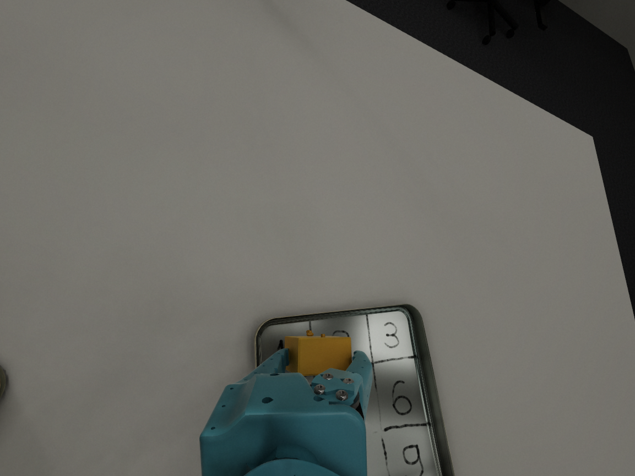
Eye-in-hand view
pixel [396, 173] vs pixel [121, 333] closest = Pixel [121, 333].
pixel [389, 223] depth estimate = 33.0cm.
camera distance difference pixel [242, 223] vs pixel [145, 265] = 4.0cm.
nearer to lens (pixel [19, 56] / pixel [538, 396]) = Pixel [19, 56].
Euclidean distance pixel [396, 173] to pixel [19, 56] = 39.7cm.
